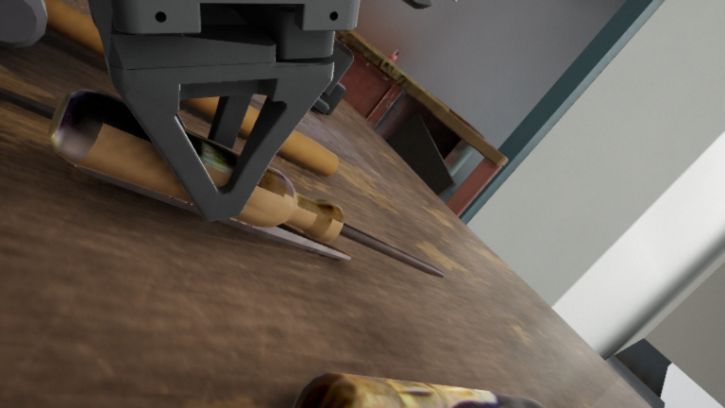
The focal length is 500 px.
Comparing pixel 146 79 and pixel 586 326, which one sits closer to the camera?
pixel 146 79

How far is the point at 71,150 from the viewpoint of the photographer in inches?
6.48

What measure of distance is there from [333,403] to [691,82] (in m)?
0.993

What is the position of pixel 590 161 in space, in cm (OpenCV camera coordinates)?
(43.9, -8.3, 96.2)

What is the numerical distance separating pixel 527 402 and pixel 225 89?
0.652 ft

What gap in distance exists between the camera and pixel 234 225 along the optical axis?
0.893 feet

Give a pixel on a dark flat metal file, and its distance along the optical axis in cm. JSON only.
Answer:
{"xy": [24, 100], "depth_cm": 23.7}

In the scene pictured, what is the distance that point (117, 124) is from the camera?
0.552 ft

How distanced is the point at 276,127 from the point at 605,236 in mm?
892

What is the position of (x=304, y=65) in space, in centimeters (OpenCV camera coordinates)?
(-1.8, -4.4, 15.8)

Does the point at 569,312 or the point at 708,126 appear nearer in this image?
the point at 708,126

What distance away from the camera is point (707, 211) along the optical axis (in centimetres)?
152.4

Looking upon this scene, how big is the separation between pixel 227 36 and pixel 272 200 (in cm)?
8.2

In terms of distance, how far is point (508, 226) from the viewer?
3.354ft

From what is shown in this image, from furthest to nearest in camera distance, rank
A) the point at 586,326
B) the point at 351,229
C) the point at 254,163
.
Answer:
1. the point at 586,326
2. the point at 351,229
3. the point at 254,163

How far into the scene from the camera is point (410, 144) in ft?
3.617

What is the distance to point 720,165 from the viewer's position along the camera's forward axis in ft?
3.545

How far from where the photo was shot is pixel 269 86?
16.2 centimetres
